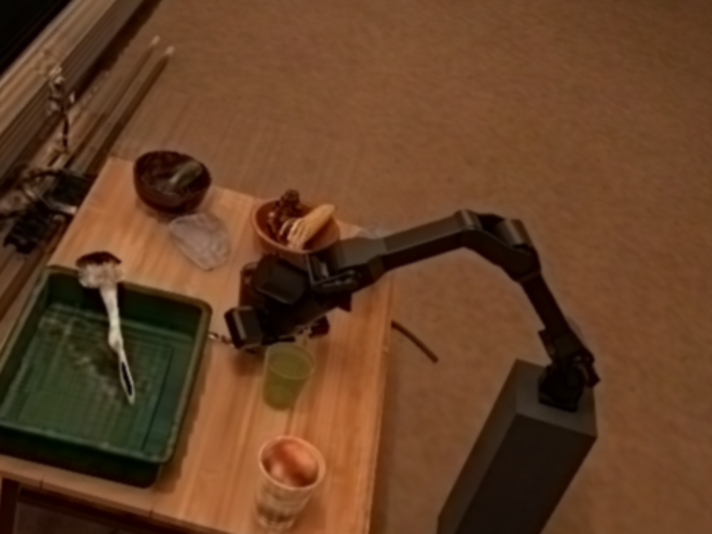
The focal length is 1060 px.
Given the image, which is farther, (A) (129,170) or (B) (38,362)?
(A) (129,170)

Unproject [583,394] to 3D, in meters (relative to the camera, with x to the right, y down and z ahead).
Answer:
(0.392, 0.220, 1.852)

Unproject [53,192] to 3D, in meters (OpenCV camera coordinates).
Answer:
(-0.736, -0.182, 2.534)

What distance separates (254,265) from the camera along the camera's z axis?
171.9 cm

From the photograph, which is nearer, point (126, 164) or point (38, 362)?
point (38, 362)

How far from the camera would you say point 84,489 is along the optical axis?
1.402 meters

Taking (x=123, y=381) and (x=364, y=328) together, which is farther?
(x=364, y=328)

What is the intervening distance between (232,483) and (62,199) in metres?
1.260

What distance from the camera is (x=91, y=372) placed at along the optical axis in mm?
1545

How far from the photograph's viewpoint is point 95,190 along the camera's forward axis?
1924 millimetres

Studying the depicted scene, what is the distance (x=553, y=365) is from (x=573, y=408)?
83mm

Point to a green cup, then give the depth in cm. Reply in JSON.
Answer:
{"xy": [287, 363], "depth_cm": 163.4}

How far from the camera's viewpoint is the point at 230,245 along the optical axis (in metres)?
1.893

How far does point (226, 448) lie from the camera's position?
5.012 feet

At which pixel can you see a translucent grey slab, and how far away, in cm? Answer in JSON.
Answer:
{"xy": [197, 246], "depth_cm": 186.7}

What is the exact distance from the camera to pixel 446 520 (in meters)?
2.056

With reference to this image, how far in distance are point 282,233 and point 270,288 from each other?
1.143 ft

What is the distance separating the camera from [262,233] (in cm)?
185.0

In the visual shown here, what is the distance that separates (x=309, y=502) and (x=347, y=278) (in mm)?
321

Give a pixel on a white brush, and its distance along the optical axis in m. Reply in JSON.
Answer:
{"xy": [97, 271], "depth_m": 1.593}
